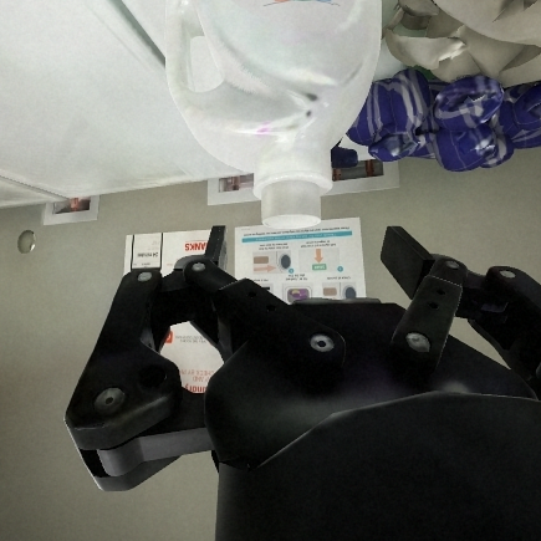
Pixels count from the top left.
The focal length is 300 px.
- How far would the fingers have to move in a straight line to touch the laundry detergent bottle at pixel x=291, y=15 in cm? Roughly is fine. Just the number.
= 16
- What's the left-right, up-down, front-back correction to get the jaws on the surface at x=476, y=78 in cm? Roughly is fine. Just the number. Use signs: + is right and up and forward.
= (26, 8, 25)
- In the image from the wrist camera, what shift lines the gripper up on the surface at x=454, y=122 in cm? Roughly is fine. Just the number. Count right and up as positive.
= (25, 3)
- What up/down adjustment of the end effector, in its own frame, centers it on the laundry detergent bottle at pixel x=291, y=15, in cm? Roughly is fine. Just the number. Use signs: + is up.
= 12
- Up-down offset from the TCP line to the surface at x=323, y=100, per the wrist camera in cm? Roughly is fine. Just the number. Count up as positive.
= 7
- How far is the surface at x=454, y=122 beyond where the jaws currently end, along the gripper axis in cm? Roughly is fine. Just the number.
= 26
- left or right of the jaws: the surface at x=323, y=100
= right
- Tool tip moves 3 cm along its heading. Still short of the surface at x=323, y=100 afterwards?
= Yep.
